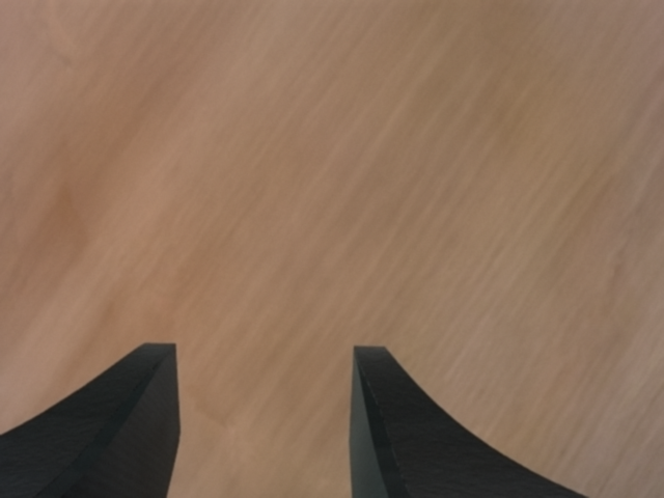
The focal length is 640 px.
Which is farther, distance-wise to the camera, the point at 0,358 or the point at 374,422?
the point at 0,358

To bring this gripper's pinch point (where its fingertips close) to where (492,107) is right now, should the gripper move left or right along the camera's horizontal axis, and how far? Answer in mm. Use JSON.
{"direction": "right", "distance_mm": 77}

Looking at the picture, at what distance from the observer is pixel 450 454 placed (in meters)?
0.079

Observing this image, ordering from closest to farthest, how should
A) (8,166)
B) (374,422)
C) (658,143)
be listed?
1. (374,422)
2. (8,166)
3. (658,143)

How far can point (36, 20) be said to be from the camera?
24.2 centimetres

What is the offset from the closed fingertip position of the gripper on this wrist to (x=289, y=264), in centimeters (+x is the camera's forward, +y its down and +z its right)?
(12.8, -2.1, -0.4)

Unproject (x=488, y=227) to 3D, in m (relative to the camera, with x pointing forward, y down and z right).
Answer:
(0.259, -0.009, 0.063)

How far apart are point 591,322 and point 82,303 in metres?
0.204

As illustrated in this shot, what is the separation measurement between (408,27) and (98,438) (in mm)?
213

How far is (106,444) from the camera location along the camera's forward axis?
81 millimetres

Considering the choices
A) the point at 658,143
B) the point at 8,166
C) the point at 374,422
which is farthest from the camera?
the point at 658,143

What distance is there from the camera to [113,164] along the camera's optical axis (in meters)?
0.247

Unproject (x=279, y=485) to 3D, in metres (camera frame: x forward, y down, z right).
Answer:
(0.257, 0.094, -0.021)

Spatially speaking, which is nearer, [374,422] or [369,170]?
[374,422]

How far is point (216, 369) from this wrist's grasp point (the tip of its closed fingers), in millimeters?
133

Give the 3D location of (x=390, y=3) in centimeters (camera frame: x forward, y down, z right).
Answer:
(25.3, -9.6, 2.3)

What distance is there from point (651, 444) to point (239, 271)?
18.5 centimetres

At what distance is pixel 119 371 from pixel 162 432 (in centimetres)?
1.5

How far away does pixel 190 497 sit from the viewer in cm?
25.4

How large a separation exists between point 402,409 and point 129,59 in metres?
0.200

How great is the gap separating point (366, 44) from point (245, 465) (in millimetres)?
173

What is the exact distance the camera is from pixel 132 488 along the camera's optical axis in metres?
0.093

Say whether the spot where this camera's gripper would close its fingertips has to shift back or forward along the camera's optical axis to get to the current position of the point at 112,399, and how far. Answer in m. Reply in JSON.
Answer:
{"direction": "back", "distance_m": 0.032}

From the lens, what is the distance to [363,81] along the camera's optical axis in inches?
9.96

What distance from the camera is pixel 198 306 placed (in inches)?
9.90

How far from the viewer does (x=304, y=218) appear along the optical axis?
25.3 centimetres
